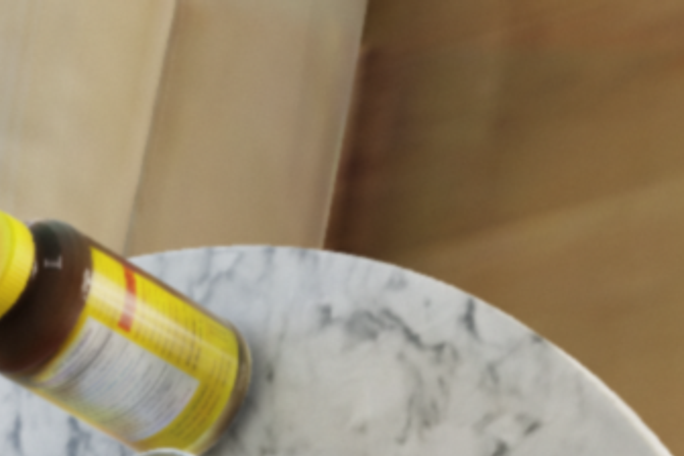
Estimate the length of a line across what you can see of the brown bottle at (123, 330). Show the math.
True size: about 7.6 cm
Opposite edges: (73, 415), (155, 276)
Apparent size = sqrt((155 - 73)^2 + (415 - 276)^2) = 161 px
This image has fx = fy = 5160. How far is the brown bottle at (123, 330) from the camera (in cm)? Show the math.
Depth = focal length * true size / apparent size = 5160 * 7.6 / 161 = 243.6 cm
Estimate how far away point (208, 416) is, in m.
2.444
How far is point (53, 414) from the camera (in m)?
2.552
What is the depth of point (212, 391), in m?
2.440
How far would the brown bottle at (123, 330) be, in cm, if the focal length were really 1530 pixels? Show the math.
Depth = focal length * true size / apparent size = 1530 * 7.6 / 161 = 72.2 cm
